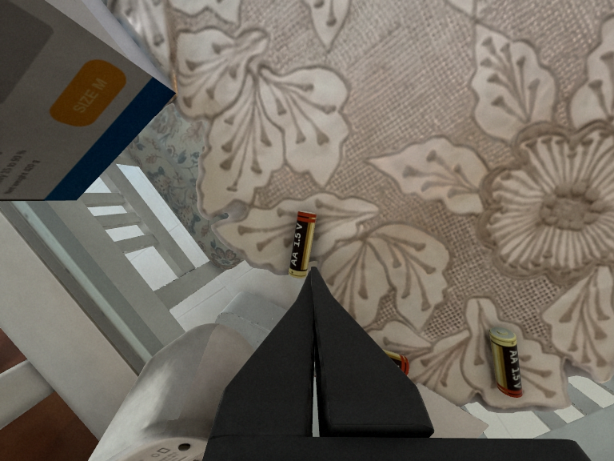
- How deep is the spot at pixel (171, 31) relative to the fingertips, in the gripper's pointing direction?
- I'd say 0.106 m.
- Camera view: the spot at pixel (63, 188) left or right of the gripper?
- Left.
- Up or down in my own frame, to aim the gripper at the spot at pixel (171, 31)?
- It's up in the gripper's frame.
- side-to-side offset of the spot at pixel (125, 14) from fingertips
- Approximately 0.135 m to the left.
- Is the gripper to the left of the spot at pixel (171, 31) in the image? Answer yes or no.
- no
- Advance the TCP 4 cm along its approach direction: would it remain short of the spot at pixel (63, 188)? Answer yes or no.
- yes
